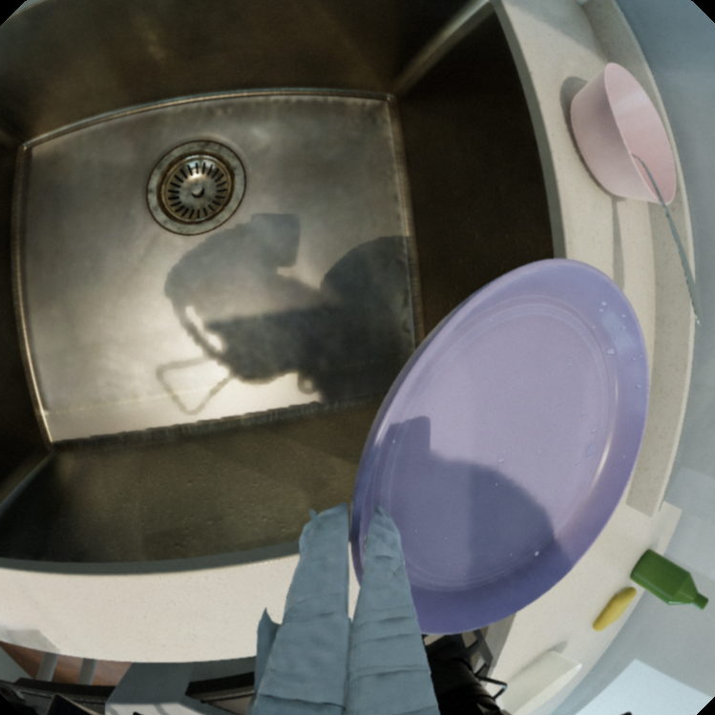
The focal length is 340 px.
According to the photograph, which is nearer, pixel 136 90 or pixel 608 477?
pixel 608 477

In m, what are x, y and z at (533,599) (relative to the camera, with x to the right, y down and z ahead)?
(0.109, 0.150, 0.152)

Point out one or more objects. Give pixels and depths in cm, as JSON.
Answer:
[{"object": "purple plate", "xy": [524, 477], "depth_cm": 15.8}, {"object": "yellow sponge", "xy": [623, 599], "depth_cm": 36.7}, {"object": "soap bottle", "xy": [654, 572], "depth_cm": 34.4}, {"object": "white container", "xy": [541, 684], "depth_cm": 27.4}, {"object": "sink drain strainer", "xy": [205, 176], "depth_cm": 31.4}]

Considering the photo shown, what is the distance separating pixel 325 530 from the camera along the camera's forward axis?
3.74 inches

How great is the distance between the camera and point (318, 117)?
0.32m

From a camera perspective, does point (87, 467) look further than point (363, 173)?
No

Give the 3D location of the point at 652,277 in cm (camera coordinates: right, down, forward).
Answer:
(29.3, -8.0, 23.8)

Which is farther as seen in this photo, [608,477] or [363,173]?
[363,173]

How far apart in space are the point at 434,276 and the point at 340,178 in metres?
0.15

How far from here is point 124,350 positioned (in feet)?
0.98

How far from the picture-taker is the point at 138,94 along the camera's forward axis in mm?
228

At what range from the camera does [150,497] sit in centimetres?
21.6

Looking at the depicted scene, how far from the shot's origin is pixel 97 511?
0.19m

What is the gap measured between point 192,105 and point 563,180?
376 mm

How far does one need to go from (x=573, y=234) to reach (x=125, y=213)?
40.9cm

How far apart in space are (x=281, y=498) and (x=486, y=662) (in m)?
0.35

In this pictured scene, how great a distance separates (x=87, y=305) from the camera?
0.28 m

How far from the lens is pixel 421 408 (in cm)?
13.0
